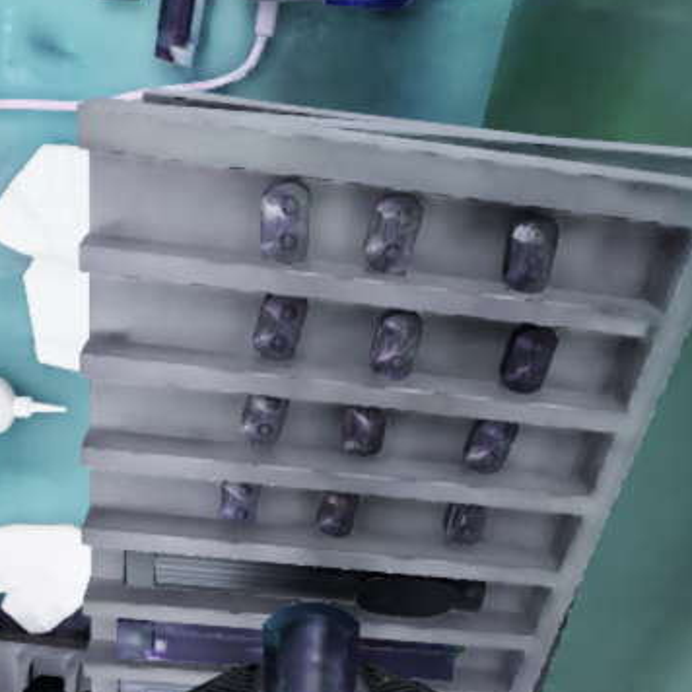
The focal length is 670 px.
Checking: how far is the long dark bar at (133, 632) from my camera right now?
~23.8 centimetres

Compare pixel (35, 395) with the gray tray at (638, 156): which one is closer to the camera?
the gray tray at (638, 156)

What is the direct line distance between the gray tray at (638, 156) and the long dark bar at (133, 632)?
~22.9 centimetres

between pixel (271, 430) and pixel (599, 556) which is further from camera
pixel (599, 556)

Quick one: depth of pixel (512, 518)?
~24.0 centimetres

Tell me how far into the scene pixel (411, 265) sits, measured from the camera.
~19.6 centimetres

